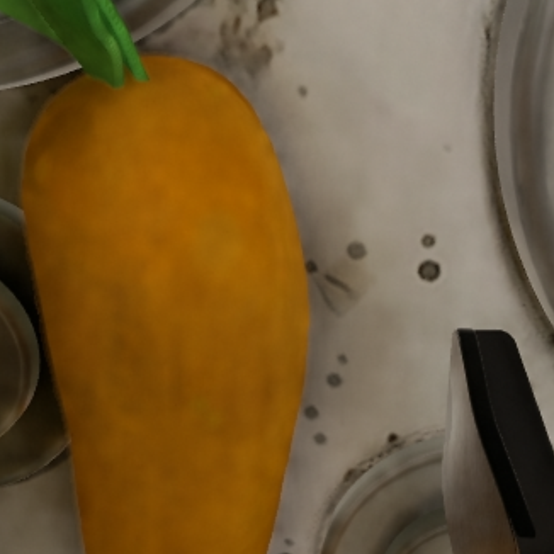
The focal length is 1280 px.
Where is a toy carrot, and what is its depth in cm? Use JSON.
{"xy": [180, 179], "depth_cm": 15.7}
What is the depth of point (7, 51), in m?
0.18
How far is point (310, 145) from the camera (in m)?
0.19
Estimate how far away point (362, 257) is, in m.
0.20
